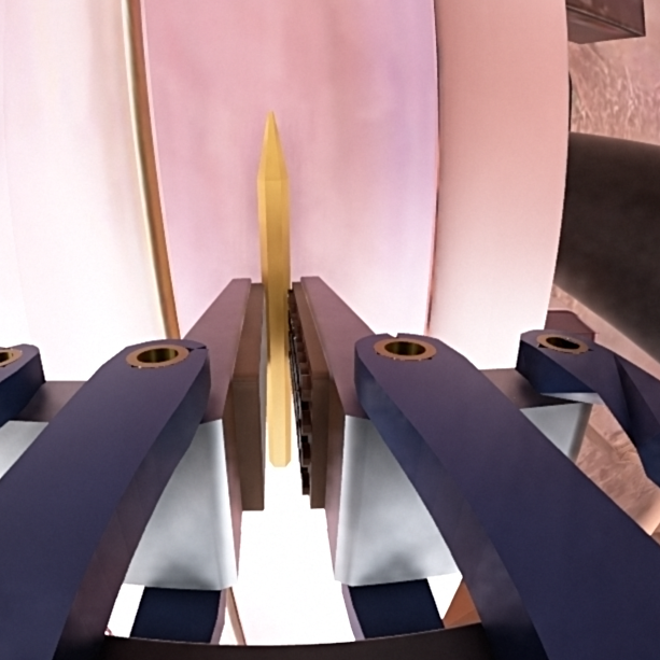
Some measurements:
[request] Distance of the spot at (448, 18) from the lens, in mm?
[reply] I'd estimate 96 mm.
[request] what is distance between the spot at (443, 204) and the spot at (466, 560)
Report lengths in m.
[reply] It comes to 0.111 m.
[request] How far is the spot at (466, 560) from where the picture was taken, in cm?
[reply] 2.0 cm from the camera.
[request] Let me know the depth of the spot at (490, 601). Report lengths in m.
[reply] The spot at (490, 601) sits about 0.017 m away.
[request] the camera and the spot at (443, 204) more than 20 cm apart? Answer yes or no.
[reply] No
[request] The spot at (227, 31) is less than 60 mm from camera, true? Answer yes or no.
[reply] No
